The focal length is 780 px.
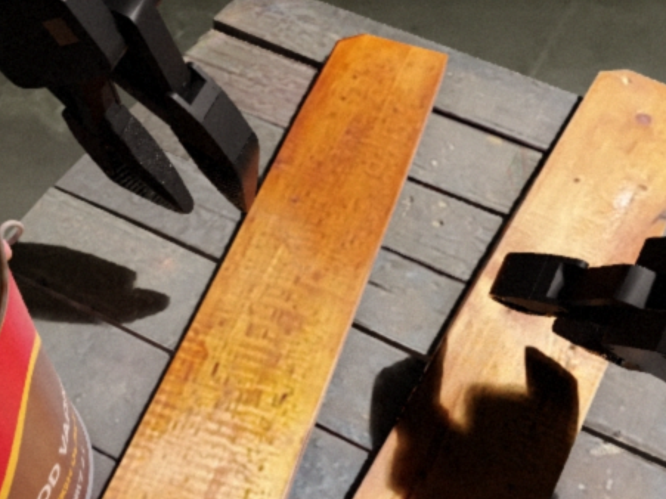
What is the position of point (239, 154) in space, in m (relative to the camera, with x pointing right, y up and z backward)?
(-0.051, 0.051, -0.429)

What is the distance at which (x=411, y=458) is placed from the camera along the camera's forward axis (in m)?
0.46

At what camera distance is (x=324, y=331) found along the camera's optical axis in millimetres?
516

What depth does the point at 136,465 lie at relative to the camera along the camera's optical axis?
45.1 cm

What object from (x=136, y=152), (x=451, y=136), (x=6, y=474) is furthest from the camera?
(x=451, y=136)

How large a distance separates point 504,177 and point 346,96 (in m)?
0.15

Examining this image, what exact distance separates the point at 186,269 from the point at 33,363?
21.7 centimetres

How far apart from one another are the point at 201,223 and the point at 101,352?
0.428ft

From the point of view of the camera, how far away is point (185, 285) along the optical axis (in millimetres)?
556

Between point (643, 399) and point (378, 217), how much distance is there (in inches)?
8.80

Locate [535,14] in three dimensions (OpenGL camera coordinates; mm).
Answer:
(545, 631, -2170)

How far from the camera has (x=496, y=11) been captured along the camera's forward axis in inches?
85.25

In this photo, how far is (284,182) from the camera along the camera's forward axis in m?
0.60

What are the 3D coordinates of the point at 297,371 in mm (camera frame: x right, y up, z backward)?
(-23, -79, -496)

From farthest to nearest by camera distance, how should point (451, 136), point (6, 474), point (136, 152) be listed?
1. point (451, 136)
2. point (136, 152)
3. point (6, 474)

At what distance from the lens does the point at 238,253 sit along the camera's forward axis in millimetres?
553

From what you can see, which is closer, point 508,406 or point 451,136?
point 508,406

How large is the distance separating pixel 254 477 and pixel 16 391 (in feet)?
0.54

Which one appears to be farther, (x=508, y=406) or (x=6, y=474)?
(x=508, y=406)

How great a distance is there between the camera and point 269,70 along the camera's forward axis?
709mm

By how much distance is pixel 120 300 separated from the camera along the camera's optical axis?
54.4cm

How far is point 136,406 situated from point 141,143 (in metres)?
0.17
